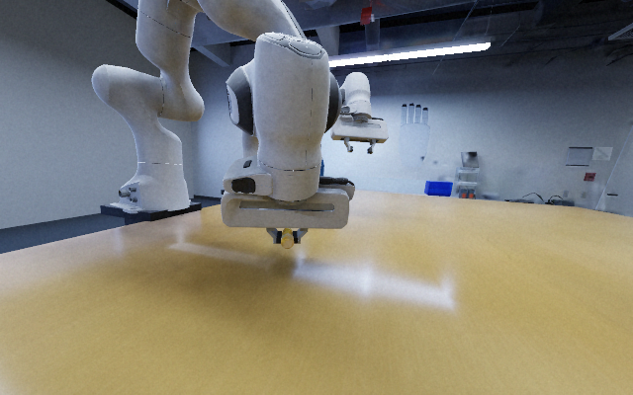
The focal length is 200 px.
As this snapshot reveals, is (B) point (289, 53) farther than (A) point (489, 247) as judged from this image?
No

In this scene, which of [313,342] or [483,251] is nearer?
[313,342]

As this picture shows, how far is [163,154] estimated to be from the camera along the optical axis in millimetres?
585

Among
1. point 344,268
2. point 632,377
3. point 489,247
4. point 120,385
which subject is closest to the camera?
point 120,385

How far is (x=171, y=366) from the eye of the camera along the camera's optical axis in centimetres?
17.1

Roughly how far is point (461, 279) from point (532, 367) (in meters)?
0.156

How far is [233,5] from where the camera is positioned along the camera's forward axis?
0.323 meters

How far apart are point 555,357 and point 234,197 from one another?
15.39 inches

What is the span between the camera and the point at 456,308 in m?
0.264

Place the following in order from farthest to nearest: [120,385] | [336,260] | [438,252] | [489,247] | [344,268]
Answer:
[489,247]
[438,252]
[336,260]
[344,268]
[120,385]

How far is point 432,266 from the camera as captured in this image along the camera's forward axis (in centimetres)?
38.0

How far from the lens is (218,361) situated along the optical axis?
0.177 m

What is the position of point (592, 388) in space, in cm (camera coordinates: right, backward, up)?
(23.5, -17.2, -16.3)

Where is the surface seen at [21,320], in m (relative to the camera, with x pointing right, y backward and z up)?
(-0.308, -0.210, -0.128)

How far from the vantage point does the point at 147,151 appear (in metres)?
0.568

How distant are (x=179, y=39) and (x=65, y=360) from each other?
642mm

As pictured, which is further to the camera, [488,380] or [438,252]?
[438,252]

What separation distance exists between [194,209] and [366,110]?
67.4cm

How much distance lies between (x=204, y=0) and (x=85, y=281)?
1.505 feet

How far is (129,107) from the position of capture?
0.523m

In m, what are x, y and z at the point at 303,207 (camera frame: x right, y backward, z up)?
(-0.021, -0.313, -0.016)

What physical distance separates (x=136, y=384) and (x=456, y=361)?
0.895ft

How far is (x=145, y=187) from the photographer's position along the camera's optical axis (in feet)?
1.875
